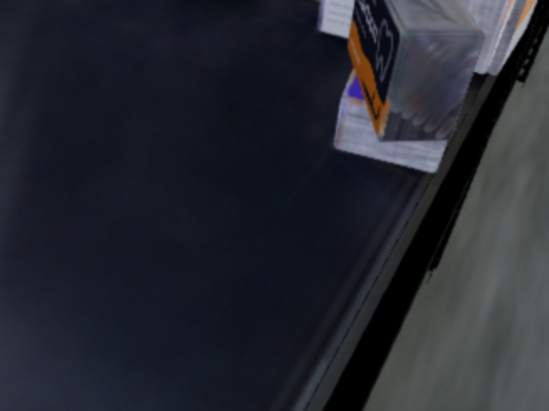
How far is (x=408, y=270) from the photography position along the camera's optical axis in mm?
746

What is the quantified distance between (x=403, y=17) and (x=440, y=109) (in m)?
0.044

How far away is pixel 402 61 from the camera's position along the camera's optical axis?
217 mm

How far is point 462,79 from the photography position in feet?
0.737

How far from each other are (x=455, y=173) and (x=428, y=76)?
0.706 meters

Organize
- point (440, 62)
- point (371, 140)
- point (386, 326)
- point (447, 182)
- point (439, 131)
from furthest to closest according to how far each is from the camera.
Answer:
point (447, 182) > point (386, 326) > point (371, 140) > point (439, 131) > point (440, 62)

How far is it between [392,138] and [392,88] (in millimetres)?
27

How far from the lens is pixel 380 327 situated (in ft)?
2.241

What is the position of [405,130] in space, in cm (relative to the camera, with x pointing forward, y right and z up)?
(24.2, 5.8, 3.4)

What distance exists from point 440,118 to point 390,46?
40mm

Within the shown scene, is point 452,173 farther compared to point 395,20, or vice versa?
point 452,173

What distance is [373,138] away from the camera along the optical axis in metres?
0.283

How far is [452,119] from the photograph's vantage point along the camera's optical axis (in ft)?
0.788

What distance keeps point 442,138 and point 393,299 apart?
19.48 inches

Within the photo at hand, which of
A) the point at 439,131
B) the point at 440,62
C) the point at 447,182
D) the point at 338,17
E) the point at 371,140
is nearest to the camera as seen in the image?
the point at 440,62

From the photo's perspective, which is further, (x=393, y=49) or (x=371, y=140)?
(x=371, y=140)

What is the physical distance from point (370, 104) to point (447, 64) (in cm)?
4.8

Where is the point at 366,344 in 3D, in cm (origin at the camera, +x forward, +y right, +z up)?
(66.6, 11.0, -16.5)

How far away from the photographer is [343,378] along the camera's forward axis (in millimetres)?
636

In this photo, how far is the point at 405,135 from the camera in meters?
0.244

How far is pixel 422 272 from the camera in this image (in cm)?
74.5

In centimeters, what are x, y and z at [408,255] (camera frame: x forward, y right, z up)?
(76.4, 18.6, -7.0)
